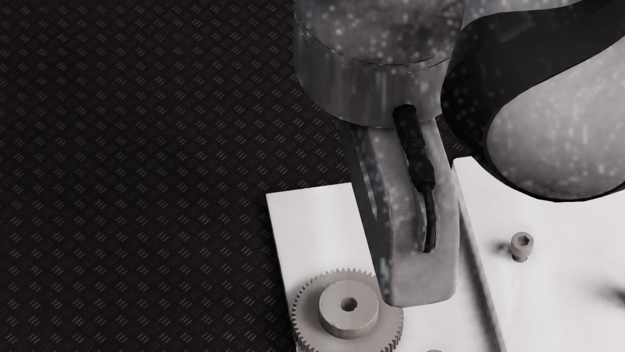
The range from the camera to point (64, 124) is 116.7 centimetres.
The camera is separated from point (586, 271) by 108.4 centimetres.
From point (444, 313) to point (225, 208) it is 14.8 centimetres.
